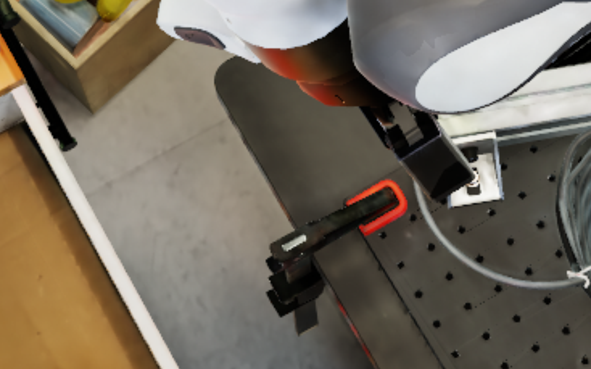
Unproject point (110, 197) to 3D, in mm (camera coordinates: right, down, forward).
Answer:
(-184, 13, 2691)

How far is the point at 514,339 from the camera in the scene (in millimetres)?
1904

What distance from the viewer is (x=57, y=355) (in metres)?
2.160

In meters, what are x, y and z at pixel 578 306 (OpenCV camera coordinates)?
(0.201, 0.087, 1.909)

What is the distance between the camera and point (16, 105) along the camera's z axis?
7.148 feet

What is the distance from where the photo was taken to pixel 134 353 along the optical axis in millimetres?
2152

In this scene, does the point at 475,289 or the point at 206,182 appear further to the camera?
the point at 206,182

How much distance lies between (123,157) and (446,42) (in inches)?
57.09

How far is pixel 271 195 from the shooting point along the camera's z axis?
2.683 meters

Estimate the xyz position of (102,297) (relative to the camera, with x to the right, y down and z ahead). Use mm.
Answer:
(-155, 90, 2167)

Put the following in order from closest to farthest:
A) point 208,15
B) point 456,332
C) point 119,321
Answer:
point 208,15 < point 456,332 < point 119,321

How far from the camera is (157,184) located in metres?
2.692

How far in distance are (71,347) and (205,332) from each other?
49.6 cm

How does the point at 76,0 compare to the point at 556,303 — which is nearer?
the point at 556,303

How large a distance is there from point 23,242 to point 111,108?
546mm

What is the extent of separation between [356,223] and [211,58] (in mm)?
826

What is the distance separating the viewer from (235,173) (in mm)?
2691

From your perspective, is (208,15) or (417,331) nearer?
(208,15)

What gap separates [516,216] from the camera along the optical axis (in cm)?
193.1

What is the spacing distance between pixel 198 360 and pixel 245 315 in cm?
6.4

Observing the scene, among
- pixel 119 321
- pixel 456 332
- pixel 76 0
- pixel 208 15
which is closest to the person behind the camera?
pixel 208 15

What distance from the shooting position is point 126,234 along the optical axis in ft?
8.790

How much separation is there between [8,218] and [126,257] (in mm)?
487
